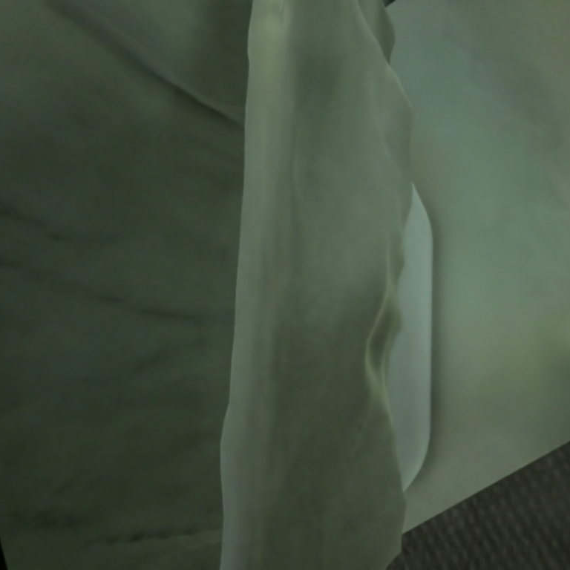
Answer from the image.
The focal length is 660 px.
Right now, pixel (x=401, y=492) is 107 mm from the gripper tips.
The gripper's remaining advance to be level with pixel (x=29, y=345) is 171 mm.
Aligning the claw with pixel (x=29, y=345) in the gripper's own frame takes 141 mm left and 57 mm down.
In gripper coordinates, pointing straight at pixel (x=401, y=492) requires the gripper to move down.
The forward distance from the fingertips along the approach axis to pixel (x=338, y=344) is 63 mm.
